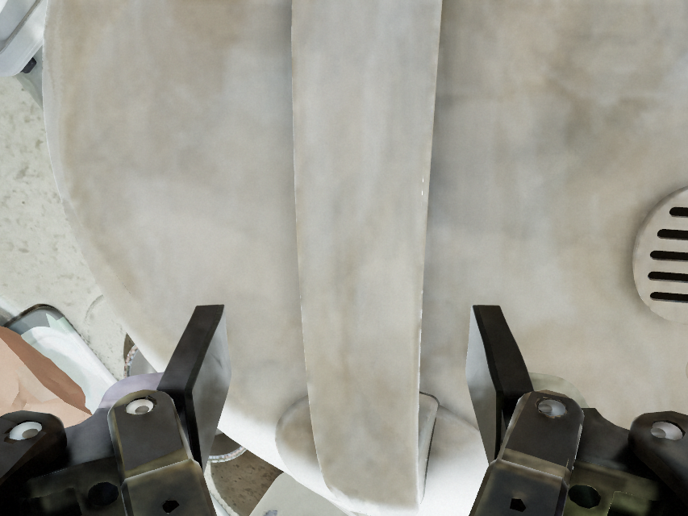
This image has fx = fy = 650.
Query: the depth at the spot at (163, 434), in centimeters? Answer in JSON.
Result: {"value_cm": 11.0}
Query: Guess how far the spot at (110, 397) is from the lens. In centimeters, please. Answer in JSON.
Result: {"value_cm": 12.9}
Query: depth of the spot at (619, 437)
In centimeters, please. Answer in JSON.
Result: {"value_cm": 11.8}
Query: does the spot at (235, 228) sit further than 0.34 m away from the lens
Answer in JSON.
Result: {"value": false}
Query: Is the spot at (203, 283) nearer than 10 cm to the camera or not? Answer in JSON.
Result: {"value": false}
